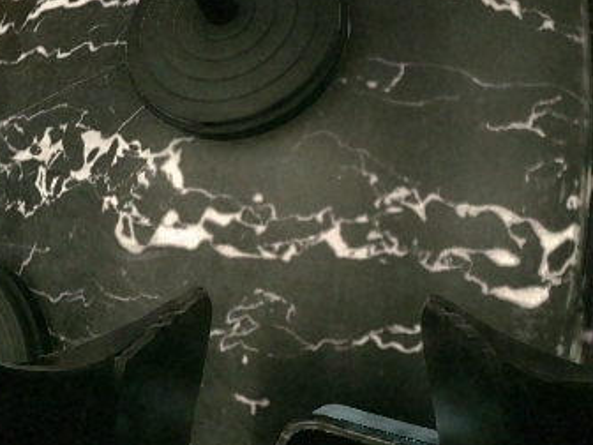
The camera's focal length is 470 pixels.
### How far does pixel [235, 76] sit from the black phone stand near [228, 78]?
~0.3 centimeters

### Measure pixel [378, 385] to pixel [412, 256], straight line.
~5.7 centimeters

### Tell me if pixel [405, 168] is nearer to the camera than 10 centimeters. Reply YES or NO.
NO

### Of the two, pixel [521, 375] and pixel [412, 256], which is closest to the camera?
Pixel [521, 375]

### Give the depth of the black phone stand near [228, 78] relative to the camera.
~19.5 centimeters

